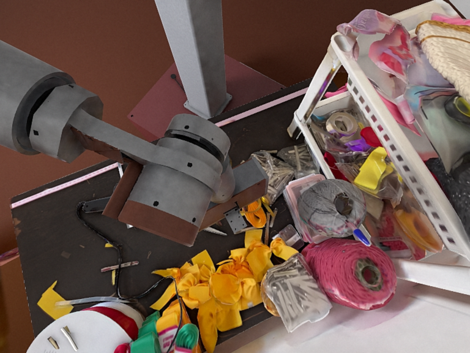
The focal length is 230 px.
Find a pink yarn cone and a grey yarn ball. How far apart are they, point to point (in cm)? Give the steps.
Pink yarn cone: at (354, 278), depth ≈ 35.4 cm
Grey yarn ball: at (354, 211), depth ≈ 37.1 cm
Gap across the image ≈ 10.4 cm
Depth gap = 37.1 - 35.4 = 1.7 cm
Total distance = sqrt(gap across the image^2 + depth gap^2) = sqrt(10.4^2 + 1.7^2) = 10.5 cm
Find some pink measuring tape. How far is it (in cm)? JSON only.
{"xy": [111, 166], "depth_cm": 56.8}
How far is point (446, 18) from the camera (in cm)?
33.3
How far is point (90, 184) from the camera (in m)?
0.557
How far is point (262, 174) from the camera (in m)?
0.354
